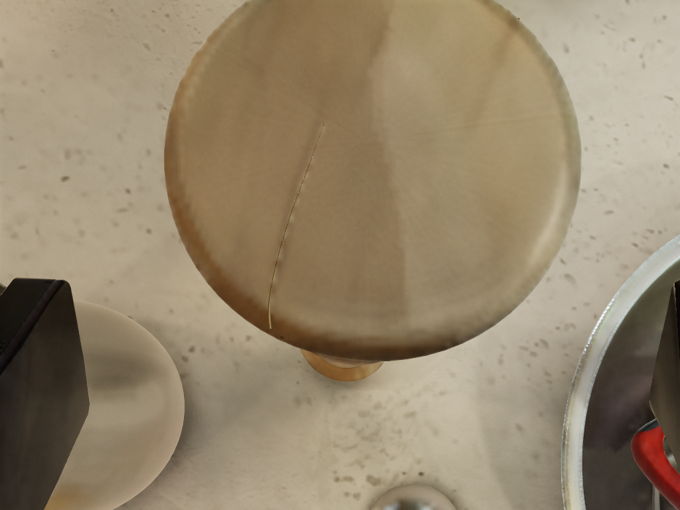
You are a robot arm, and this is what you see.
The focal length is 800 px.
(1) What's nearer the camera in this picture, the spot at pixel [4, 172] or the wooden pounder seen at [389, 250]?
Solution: the wooden pounder seen at [389, 250]
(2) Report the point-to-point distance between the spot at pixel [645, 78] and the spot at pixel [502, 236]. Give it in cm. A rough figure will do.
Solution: roughly 34 centimeters
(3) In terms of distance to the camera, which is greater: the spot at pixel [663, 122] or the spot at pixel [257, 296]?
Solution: the spot at pixel [663, 122]
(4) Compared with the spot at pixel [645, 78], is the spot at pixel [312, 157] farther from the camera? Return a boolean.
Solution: false
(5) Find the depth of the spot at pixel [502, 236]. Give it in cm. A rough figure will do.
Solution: roughly 8 centimeters
